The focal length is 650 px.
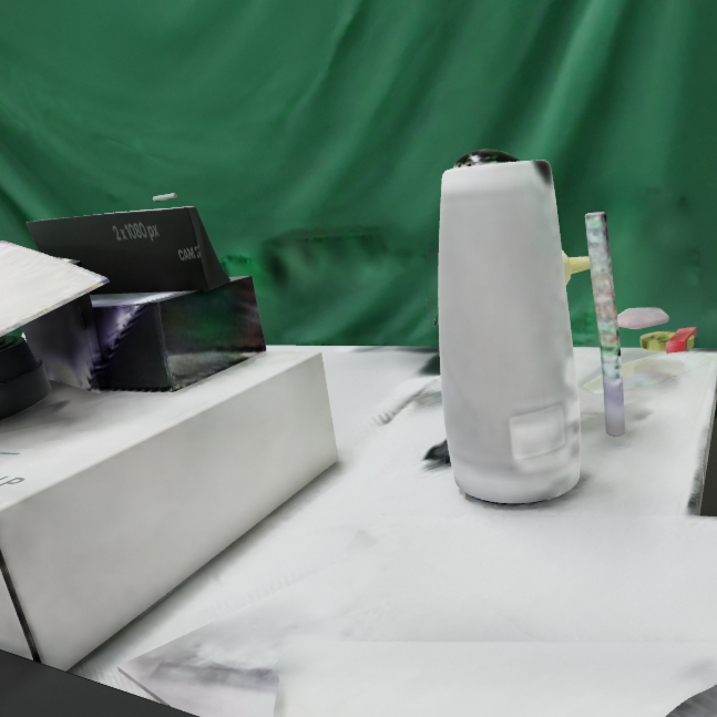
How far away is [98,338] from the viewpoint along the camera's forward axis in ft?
1.86

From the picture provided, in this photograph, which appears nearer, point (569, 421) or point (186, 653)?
point (186, 653)

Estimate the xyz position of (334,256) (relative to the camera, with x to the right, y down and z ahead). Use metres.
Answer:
(-0.042, -0.187, 1.204)

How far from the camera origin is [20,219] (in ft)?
5.36

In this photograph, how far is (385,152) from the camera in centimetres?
107.5

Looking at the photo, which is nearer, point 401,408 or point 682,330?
point 401,408

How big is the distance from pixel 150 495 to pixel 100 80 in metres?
1.22

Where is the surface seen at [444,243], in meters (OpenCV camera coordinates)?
(0.065, -0.085, 0.480)

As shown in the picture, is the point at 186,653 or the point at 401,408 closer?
the point at 186,653

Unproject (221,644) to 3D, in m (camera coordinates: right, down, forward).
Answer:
(-0.081, 0.171, 0.390)

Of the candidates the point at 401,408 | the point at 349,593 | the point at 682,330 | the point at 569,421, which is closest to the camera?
the point at 349,593

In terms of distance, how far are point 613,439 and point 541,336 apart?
0.655 ft

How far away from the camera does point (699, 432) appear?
58.5 centimetres

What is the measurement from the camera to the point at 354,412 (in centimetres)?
78.5

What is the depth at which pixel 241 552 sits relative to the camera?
0.50m

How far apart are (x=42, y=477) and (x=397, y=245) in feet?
2.69

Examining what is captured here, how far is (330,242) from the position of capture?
1.20 metres

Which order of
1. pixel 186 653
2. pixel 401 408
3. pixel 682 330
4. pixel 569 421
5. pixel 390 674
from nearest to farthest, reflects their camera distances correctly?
pixel 390 674, pixel 186 653, pixel 569 421, pixel 401 408, pixel 682 330

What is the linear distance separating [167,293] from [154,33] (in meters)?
0.92

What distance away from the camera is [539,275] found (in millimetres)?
455

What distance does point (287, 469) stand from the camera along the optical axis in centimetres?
57.5

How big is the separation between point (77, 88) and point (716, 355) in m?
1.34

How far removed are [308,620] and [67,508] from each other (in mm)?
158
